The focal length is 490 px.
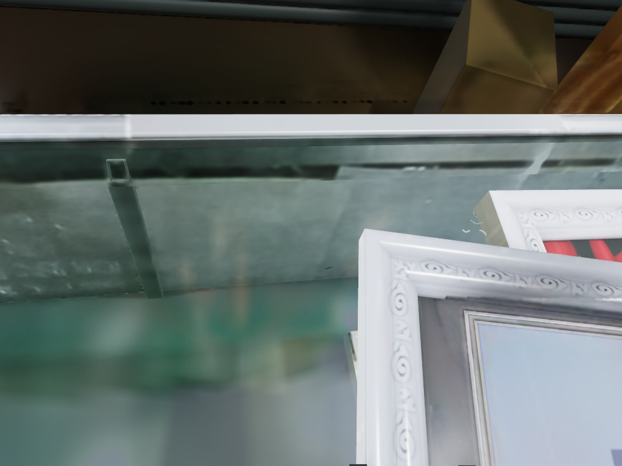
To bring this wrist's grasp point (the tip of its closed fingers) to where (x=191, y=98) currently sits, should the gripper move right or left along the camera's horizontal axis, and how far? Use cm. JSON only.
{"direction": "left", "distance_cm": 46.5}

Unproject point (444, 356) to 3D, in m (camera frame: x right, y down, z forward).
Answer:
(0.064, 0.059, 0.231)

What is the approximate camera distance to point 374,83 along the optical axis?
191.7 centimetres

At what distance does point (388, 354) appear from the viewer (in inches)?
8.58

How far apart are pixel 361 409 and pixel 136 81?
5.780 ft

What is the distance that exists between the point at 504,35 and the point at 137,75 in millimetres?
1231

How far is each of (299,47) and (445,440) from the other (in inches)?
76.16

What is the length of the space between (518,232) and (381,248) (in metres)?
0.093

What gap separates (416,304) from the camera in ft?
0.786

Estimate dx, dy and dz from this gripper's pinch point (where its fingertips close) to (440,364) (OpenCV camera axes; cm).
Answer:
(2.2, -3.7, 4.2)

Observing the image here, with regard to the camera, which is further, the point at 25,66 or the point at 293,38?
the point at 293,38

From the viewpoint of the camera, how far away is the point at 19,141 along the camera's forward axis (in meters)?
0.284

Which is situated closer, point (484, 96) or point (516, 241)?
point (516, 241)

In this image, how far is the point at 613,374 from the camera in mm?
240

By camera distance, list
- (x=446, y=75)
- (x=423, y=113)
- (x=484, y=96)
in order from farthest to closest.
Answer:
1. (x=423, y=113)
2. (x=446, y=75)
3. (x=484, y=96)

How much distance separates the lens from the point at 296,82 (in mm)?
1850

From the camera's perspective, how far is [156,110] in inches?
66.10

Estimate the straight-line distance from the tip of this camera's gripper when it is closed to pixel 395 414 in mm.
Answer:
29

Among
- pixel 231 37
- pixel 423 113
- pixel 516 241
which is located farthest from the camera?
pixel 231 37

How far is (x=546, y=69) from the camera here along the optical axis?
1.128 metres

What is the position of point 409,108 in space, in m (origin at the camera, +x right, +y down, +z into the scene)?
(0.379, -0.482, 1.879)

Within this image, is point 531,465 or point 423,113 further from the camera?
point 423,113

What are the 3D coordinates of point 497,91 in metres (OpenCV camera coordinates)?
(0.436, -0.331, 1.136)

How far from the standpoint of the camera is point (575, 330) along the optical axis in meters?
0.249

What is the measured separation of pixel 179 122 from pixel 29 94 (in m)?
1.624

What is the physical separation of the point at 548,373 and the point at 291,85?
1.734 meters
